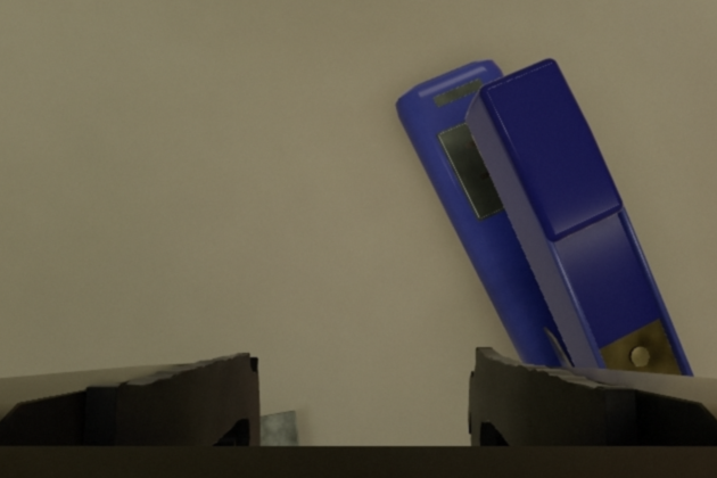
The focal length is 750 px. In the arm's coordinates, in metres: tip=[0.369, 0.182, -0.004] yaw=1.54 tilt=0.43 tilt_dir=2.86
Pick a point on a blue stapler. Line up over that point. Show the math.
Blue stapler: at (508, 166)
Going straight down, the gripper lands at: (331, 377)
Offset right in the picture ≈ 0.038 m
Offset up in the picture ≈ 0.050 m
Picture right, in the arm's axes = (cos(yaw), sin(yaw)) = (cos(1.54), sin(1.54)) = (0.031, 1.000)
Picture up, in the arm's axes = (-sin(yaw), cos(yaw)) = (-1.000, 0.031)
Move = offset right * picture right + offset up * picture up = 0.038 * (0.031, 1.000) + 0.050 * (-1.000, 0.031) = (-0.049, 0.040) m
New position = tip + move = (0.369, 0.182) + (-0.049, 0.040) = (0.320, 0.222) m
Distance to move = sqrt((-0.049)^2 + 0.040^2) = 0.063 m
Lined up already (within 0.02 m)? 0.063 >= 0.02, so no
